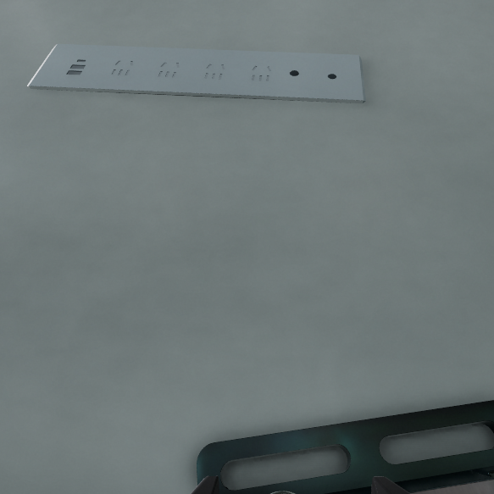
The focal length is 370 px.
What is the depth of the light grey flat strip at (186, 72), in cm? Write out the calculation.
True size ≈ 29.4 cm
Opposite edges: (39, 67), (363, 79)
Size in the image = √((363 − 39)² + (79 − 67)²) = 324 px
Distance from the camera = focal length × true size ÷ size in the image = 370 × 29.4 ÷ 324 = 33.6 cm
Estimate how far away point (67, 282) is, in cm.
22.2
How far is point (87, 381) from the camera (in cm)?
19.1
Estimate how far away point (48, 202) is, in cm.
25.5
